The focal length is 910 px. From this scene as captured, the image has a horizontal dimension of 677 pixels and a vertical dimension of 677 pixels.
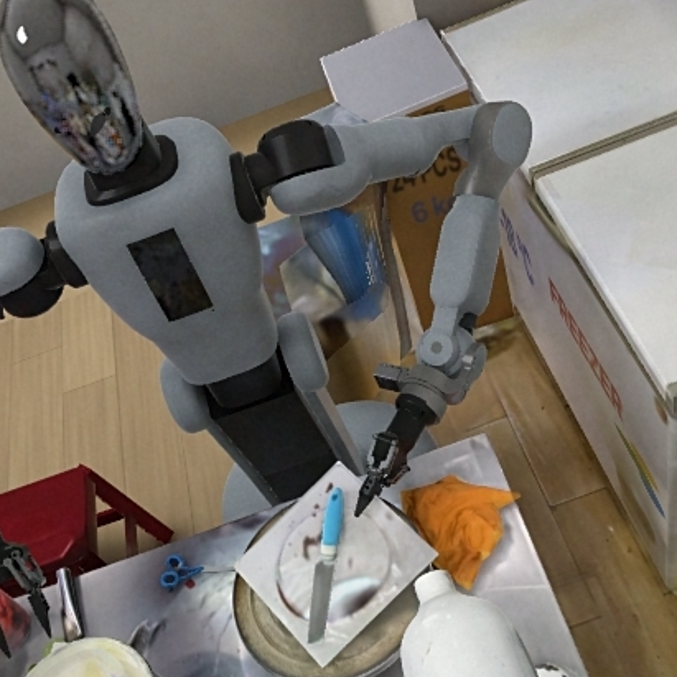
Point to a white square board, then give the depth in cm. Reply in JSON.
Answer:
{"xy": [373, 570], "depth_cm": 124.8}

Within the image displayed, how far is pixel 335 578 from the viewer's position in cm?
125.6

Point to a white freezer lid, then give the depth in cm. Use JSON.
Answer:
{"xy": [653, 292], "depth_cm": 156.2}

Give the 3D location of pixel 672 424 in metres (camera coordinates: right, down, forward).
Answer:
(0.549, 0.141, 1.496)

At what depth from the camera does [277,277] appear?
9.871 ft

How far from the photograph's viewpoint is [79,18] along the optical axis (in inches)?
40.65

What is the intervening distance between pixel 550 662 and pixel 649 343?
0.55 meters

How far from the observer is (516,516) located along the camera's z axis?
140.7 cm

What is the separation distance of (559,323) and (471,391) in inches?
19.12

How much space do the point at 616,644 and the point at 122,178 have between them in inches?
58.87

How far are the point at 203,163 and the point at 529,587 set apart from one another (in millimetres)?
766

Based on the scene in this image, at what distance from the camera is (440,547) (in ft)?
4.50

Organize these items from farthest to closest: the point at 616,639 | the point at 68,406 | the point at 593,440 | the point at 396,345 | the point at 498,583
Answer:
1. the point at 68,406
2. the point at 396,345
3. the point at 593,440
4. the point at 616,639
5. the point at 498,583

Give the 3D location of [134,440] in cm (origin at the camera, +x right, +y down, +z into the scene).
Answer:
(-61.9, 31.0, 273.8)

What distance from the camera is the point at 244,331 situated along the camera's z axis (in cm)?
139.4

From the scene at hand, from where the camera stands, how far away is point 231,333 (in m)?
1.39

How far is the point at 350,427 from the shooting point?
2230 mm

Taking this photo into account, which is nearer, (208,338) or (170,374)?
(208,338)

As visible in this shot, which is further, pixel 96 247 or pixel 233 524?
pixel 233 524
